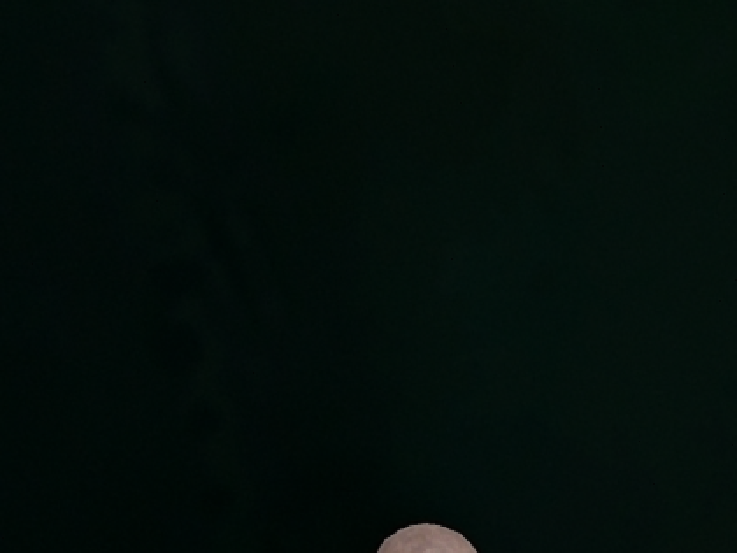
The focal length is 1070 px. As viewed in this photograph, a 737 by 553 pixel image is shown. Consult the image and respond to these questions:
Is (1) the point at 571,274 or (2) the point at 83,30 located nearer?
(2) the point at 83,30

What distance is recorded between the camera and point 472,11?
0.194 m

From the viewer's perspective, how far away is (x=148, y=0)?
0.178 m

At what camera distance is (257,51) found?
183 mm

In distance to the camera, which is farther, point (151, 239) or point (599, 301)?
point (599, 301)

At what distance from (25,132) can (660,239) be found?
4.58 inches

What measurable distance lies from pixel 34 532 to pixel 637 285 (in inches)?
4.53

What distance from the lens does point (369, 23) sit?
7.43 inches

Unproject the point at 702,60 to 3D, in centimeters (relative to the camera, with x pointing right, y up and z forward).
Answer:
(6.4, 4.2, 20.7)

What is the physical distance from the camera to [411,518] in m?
0.189

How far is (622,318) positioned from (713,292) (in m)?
0.020

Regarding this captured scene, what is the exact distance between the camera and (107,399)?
0.576 feet

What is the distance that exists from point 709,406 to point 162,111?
116 mm

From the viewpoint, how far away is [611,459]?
20.0 cm

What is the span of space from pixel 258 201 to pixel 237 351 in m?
0.026

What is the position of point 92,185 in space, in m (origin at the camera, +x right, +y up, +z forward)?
(-0.045, 0.015, 0.175)

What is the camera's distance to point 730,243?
0.683ft

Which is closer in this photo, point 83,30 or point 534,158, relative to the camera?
point 83,30

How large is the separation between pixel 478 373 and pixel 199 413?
50 mm

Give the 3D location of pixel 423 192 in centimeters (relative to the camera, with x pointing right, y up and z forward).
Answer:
(1.0, 1.5, 19.1)

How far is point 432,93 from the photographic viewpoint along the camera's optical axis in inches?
7.55
